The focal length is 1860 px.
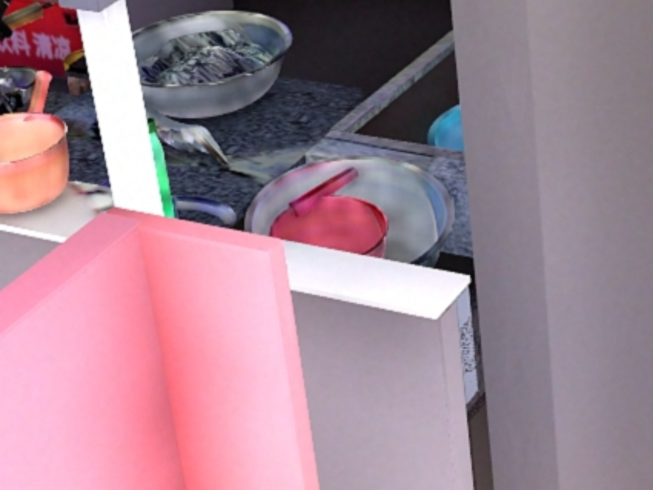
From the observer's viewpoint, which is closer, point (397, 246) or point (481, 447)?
point (481, 447)

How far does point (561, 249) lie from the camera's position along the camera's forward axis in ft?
9.032

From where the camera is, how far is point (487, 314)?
280.9 centimetres

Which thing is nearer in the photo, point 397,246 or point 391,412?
point 391,412

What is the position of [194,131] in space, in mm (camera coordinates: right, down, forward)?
(-238, -205, 3371)

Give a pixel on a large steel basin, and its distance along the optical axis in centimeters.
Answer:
[175,105], 345.9 centimeters

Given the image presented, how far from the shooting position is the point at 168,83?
3545 millimetres

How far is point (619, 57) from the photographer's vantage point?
2.826m

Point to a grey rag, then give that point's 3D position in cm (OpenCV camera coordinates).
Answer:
(198, 139), at (-22.9, -19.1, 335.8)

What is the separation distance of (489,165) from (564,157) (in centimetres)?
11.9

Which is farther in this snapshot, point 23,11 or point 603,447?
point 23,11

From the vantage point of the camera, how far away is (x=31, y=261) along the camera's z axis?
10.232ft

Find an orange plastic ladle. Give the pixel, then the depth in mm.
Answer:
(23, 165), 3063 mm

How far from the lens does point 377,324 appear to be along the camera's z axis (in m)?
2.780

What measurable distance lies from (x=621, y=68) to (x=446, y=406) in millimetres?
581

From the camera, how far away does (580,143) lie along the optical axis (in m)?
2.747

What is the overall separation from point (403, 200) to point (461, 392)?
53.5 centimetres

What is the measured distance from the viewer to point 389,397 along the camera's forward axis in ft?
9.319

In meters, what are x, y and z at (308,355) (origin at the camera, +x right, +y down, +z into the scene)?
(-0.028, 0.171, 2.888)

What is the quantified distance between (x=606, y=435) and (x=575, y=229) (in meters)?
0.433
